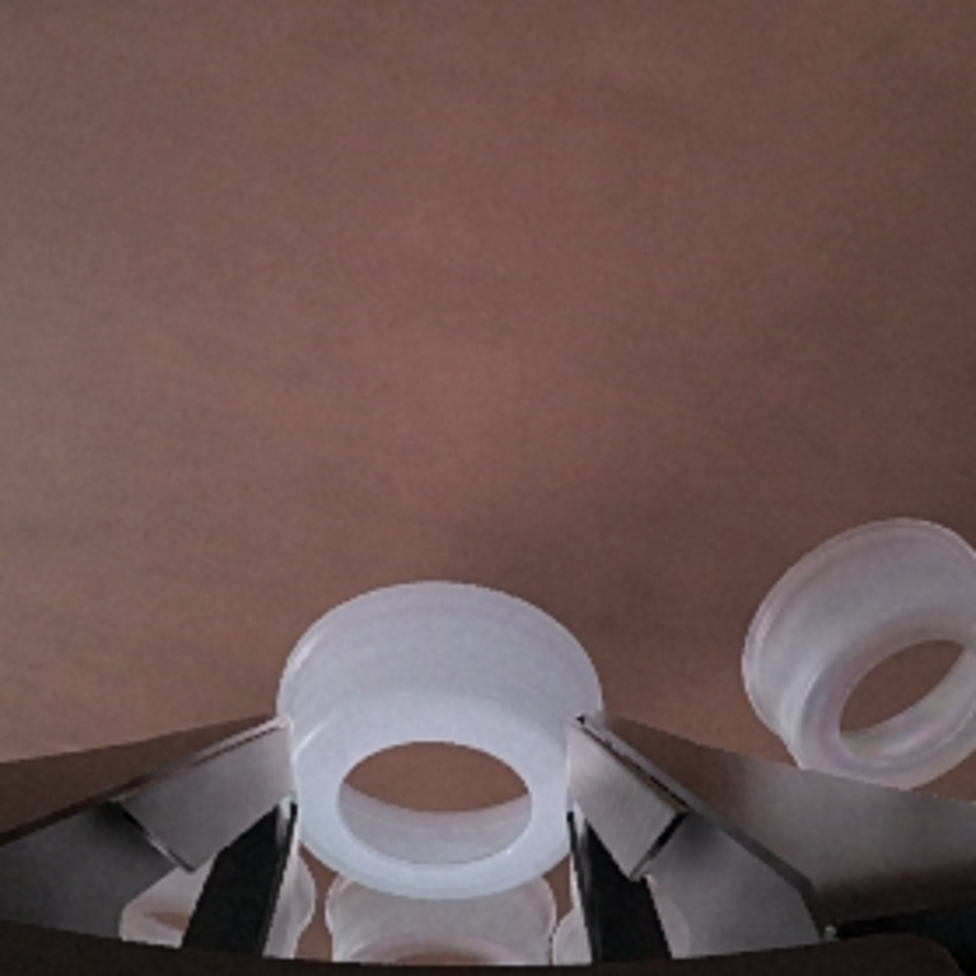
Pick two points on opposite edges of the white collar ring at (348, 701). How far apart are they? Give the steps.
Actual span ≈ 3.1 cm
Edges: (293, 739), (565, 739)
Span in pixels = 565 - 293 = 272 px
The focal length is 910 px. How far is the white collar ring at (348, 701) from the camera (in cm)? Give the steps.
Distance from the camera = focal length · actual span / span in pixels = 910 · 3.1 / 272 = 10.4 cm
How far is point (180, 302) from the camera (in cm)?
11.3
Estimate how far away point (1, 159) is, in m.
0.105
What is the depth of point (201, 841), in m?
0.069
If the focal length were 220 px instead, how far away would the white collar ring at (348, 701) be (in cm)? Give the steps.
Distance from the camera = focal length · actual span / span in pixels = 220 · 3.1 / 272 = 2.5 cm
